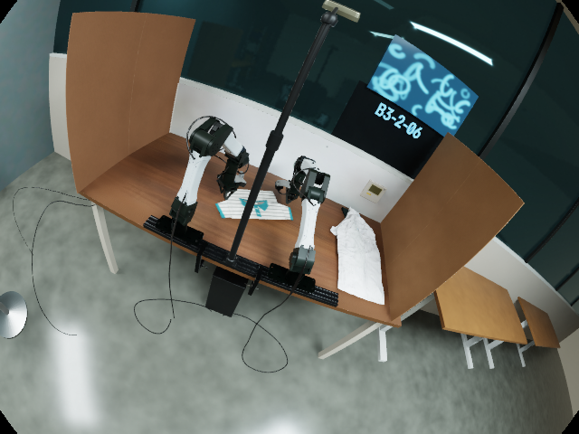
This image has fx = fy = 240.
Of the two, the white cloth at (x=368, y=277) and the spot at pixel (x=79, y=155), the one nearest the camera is the spot at pixel (x=79, y=155).
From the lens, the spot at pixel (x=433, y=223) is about 101 centimetres away.
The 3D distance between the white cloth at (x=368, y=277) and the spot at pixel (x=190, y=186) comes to 93 centimetres.
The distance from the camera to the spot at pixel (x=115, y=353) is 97 centimetres.
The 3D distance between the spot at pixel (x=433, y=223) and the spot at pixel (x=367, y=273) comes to 42 centimetres.
